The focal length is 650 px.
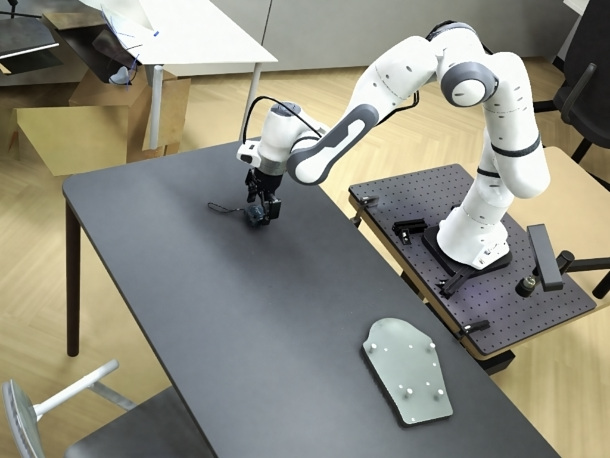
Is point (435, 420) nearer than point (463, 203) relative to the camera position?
Yes

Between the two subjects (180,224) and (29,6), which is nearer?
(180,224)

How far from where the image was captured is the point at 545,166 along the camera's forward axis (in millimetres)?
1529

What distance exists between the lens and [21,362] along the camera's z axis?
2.107 m

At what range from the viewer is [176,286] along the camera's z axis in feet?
5.083

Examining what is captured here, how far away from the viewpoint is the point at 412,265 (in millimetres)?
1786

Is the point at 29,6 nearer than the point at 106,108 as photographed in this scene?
No

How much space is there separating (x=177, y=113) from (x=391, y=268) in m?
1.286

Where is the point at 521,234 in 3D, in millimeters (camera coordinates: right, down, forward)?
(671, 18, 2007)

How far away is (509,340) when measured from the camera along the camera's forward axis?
5.485ft

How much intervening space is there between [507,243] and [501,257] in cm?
10.7

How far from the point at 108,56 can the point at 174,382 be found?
5.923ft

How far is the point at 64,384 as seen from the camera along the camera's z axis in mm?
2090

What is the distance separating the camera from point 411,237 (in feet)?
6.132

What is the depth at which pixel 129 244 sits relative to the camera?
1608mm

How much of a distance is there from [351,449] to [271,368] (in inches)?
9.64

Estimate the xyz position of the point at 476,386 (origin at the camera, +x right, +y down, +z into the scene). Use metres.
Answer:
(0.412, 0.379, 1.557)
